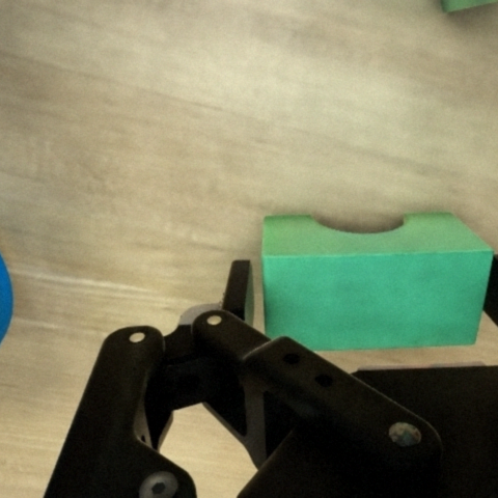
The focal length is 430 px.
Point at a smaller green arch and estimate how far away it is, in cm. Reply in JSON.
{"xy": [438, 271], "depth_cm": 13.9}
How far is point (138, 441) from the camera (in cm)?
7.5
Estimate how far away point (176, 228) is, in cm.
17.1
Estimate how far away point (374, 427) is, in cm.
7.3
